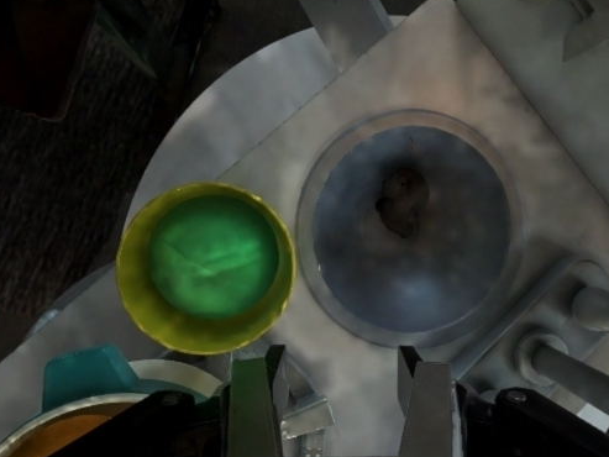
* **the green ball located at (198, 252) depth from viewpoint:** 188 millimeters
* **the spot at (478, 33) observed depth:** 281 millimeters
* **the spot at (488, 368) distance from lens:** 274 millimeters
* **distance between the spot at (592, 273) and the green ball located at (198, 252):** 265 millimeters
